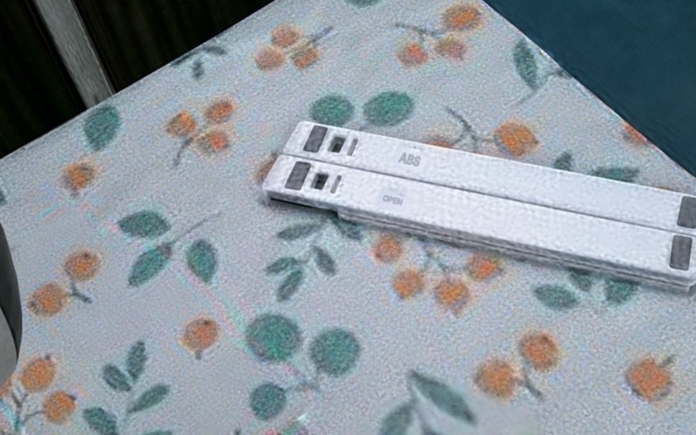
Along the camera's viewing axis, the white long box seen at (379, 189) is 621 millimetres out.
Along the camera's viewing axis, the point at (266, 211) is 643 millimetres out.
Along the camera's viewing axis, the point at (599, 23) is 711 millimetres out.
Along the camera's viewing axis, the point at (222, 54) is 738 millimetres out.
